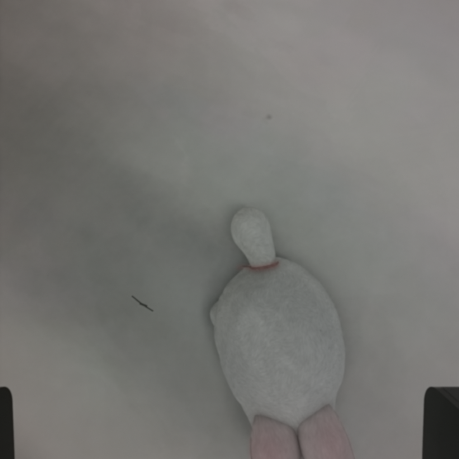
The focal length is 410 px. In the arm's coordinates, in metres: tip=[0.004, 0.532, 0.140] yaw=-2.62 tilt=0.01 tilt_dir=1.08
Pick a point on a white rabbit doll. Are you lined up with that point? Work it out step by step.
White rabbit doll: at (281, 379)
Where the gripper would land: (229, 265)
Offset right in the picture ≈ 0.029 m
Offset up in the picture ≈ -0.049 m
Picture right, in the arm's axes = (cos(yaw), sin(yaw)) = (cos(-2.62), sin(-2.62)) = (-0.867, -0.498)
Picture up, in the arm's axes = (-sin(yaw), cos(yaw)) = (0.498, -0.867)
Move = offset right × picture right + offset up × picture up = 0.029 × (-0.867, -0.498) + (-0.049) × (0.498, -0.867) = (-0.050, 0.028) m
Target = tip + move = (0.004, 0.532) + (-0.050, 0.028) = (-0.046, 0.560) m
Length of the move = √((-0.050)² + 0.028²) = 0.057 m
Lined up (within 0.02 m)? 0.057 ≥ 0.02, so no
